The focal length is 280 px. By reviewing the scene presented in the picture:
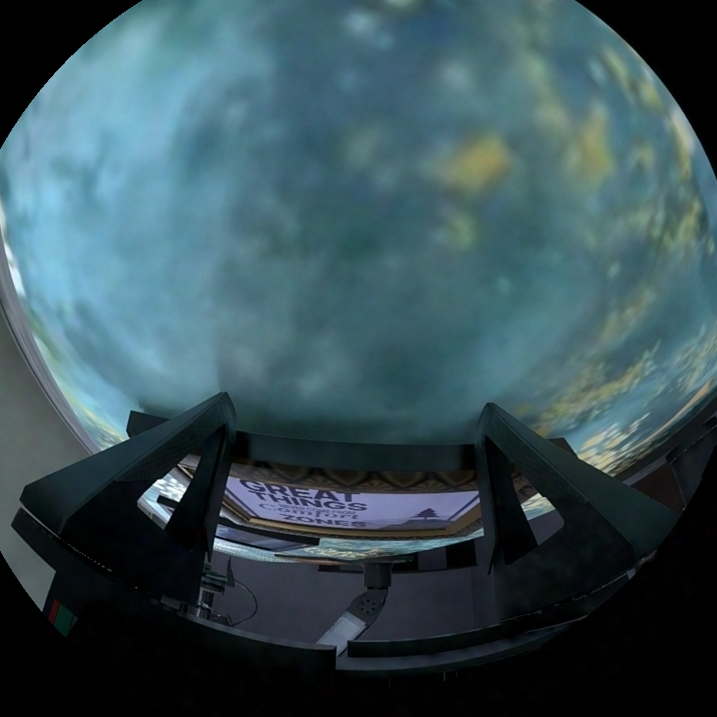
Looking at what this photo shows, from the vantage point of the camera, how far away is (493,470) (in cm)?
8.8

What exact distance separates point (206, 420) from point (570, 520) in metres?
0.106

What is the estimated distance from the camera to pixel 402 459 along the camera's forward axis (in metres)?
0.101

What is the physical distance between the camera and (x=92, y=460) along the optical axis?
4.4cm

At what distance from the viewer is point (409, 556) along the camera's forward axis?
0.473 m

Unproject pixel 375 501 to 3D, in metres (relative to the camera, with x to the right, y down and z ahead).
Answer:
(0.009, 0.075, 0.136)

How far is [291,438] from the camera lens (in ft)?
0.348

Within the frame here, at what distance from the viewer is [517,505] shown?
7.9 cm

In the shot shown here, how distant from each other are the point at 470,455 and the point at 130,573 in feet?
0.387

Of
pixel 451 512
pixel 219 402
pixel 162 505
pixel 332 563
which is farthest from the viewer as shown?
pixel 332 563

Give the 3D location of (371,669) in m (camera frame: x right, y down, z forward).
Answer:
(0.002, 0.053, 0.027)

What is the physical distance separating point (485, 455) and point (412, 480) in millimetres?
28

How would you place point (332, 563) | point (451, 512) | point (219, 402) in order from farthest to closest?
point (332, 563) → point (451, 512) → point (219, 402)

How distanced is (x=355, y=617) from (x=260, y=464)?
23.25 inches

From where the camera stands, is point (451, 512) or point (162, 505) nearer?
point (451, 512)

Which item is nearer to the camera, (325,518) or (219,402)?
(219,402)

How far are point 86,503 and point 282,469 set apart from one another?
0.071m

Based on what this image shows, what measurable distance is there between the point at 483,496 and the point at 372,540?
0.504 feet

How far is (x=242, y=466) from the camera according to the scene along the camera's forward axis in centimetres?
9.8

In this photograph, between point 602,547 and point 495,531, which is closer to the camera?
point 602,547

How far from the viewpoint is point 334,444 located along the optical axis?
0.345 ft

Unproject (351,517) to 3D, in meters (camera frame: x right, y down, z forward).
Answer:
(-0.005, 0.103, 0.165)

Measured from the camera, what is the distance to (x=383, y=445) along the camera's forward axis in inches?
4.14
